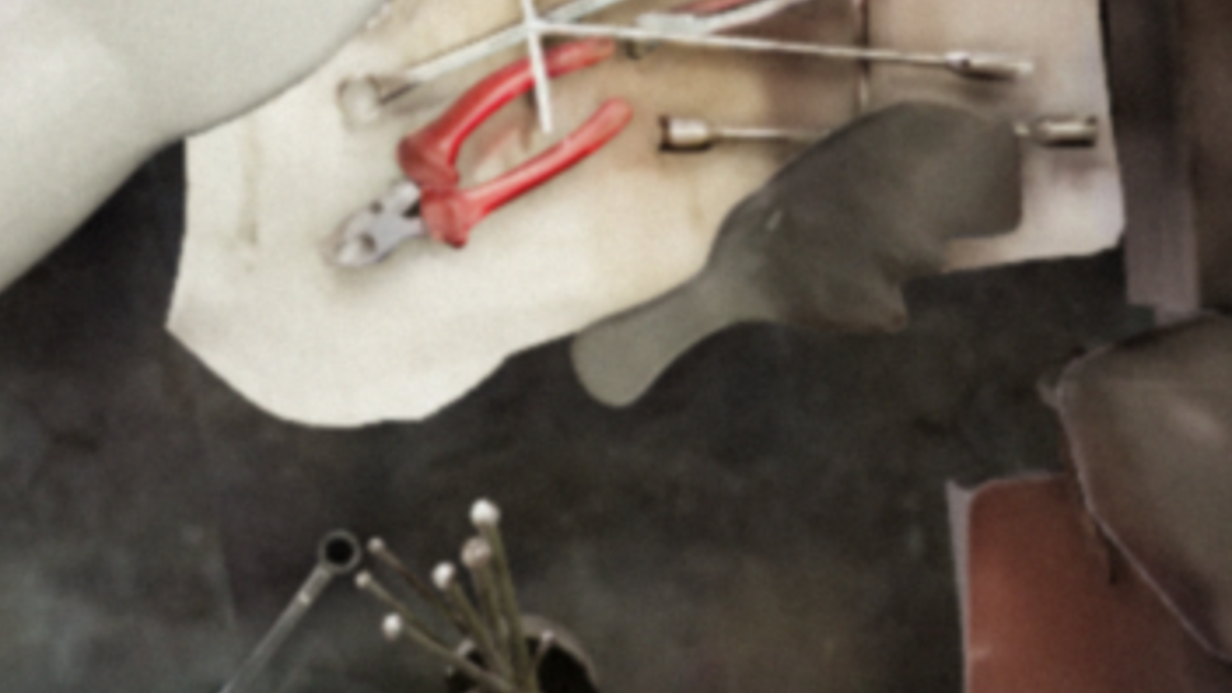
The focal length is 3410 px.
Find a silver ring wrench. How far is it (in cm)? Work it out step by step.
Pixel: (491, 43)
Opposite edges: (336, 108), (503, 24)
Apparent span = √((503 - 336)² + (108 - 24)²) = 187 px
Real span ≈ 9.7 cm
Depth = focal length · real span / apparent span = 3410 · 9.7 / 187 = 176.9 cm
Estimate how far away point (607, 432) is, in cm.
211.3
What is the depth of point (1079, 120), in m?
1.80
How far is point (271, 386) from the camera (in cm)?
180.1
